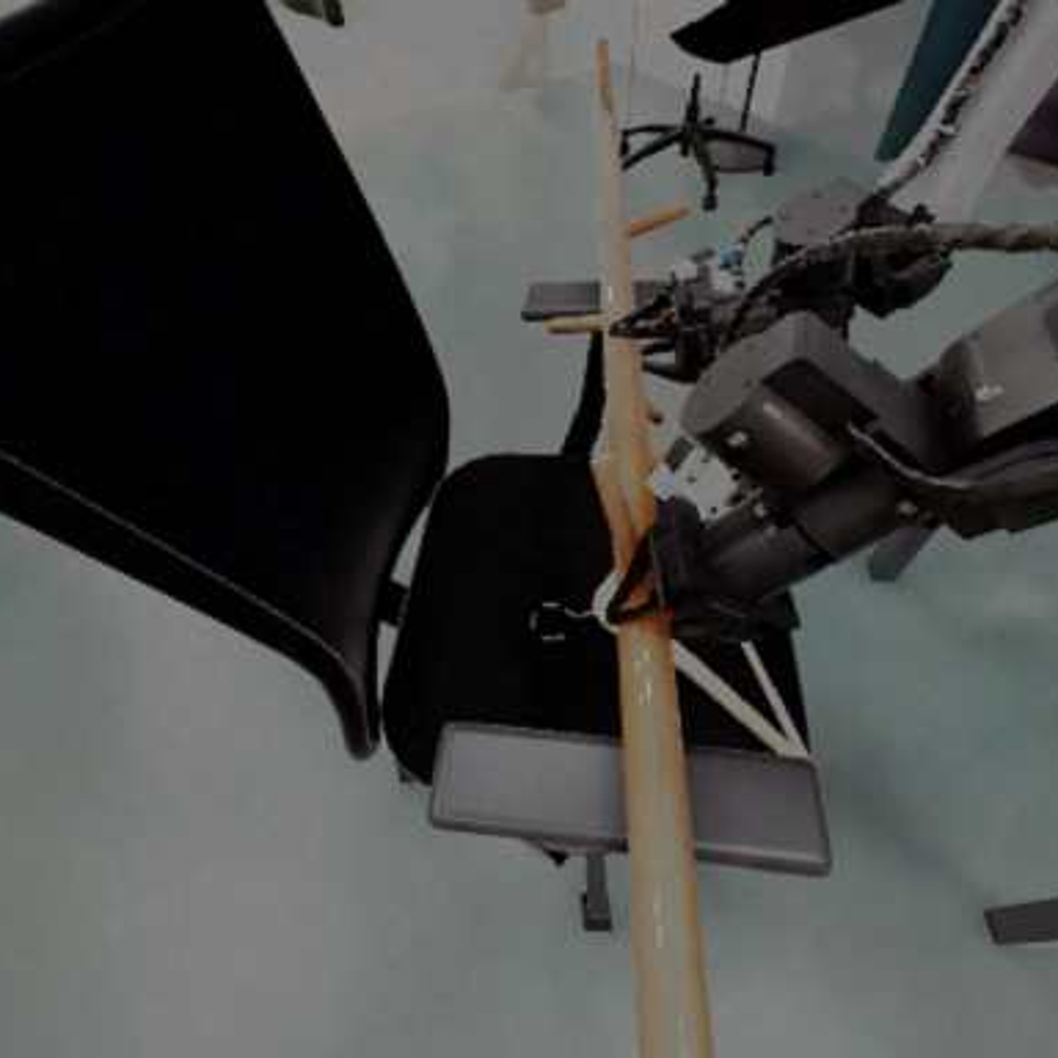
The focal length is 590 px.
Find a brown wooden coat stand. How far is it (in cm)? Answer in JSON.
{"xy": [668, 1015], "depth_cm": 28.1}
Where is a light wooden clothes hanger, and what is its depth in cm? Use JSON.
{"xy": [709, 679], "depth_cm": 65.7}
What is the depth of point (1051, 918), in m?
0.754
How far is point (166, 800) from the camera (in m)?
1.081
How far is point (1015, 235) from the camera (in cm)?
20.4
